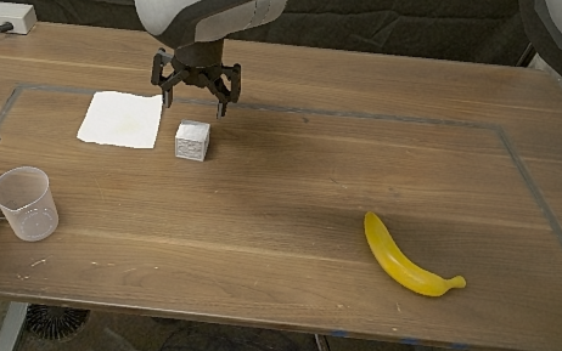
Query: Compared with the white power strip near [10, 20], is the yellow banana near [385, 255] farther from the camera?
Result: no
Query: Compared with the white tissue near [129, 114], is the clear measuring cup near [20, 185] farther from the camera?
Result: no
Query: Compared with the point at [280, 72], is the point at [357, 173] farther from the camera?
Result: no
